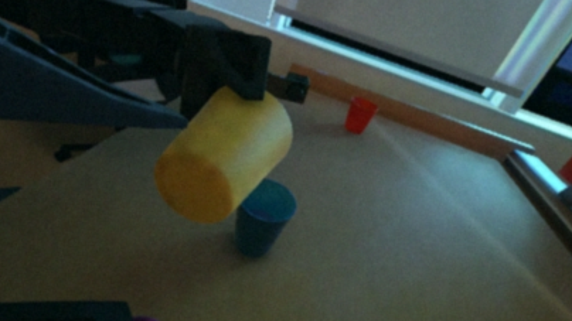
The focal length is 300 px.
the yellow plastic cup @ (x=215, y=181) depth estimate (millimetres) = 168
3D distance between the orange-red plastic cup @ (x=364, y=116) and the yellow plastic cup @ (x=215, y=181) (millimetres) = 675
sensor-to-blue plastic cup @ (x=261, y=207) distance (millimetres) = 438
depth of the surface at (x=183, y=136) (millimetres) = 176
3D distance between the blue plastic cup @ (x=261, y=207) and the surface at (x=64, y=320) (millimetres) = 303
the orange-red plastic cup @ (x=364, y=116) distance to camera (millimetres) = 783
